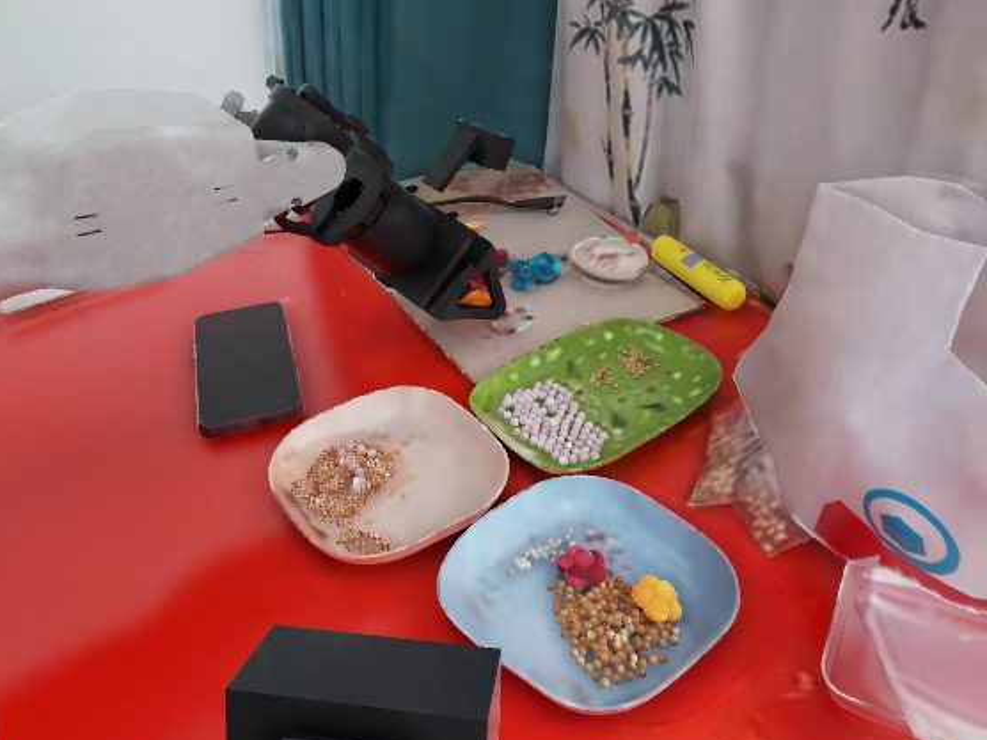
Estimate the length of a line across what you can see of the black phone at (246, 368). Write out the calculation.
Physical size ≈ 7.4 cm
Opposite edges: (195, 379), (294, 359)
Size in the image = √((294 − 195)² + (379 − 359)²) = 101 px
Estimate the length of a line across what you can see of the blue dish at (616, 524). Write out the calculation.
Physical size ≈ 12.9 cm
Opposite edges: (489, 511), (688, 667)
Size in the image = √((688 − 489)² + (667 − 511)²) = 253 px
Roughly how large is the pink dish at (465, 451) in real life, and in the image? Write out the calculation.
Physical size ≈ 13.5 cm
Opposite edges: (291, 521), (482, 425)
Size in the image = √((482 − 291)² + (521 − 425)²) = 214 px
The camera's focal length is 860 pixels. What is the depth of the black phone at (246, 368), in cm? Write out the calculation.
Depth = focal length × physical size ÷ size in the image = 860 × 7.4 ÷ 101 = 63.0 cm
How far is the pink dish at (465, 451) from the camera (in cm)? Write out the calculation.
Depth = focal length × physical size ÷ size in the image = 860 × 13.5 ÷ 214 = 54.3 cm
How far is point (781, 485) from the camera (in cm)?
49.0
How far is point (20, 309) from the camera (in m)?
0.746
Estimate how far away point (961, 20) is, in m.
0.449
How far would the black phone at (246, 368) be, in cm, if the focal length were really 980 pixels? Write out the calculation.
Depth = focal length × physical size ÷ size in the image = 980 × 7.4 ÷ 101 = 71.8 cm
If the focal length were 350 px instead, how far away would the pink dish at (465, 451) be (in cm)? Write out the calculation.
Depth = focal length × physical size ÷ size in the image = 350 × 13.5 ÷ 214 = 22.1 cm
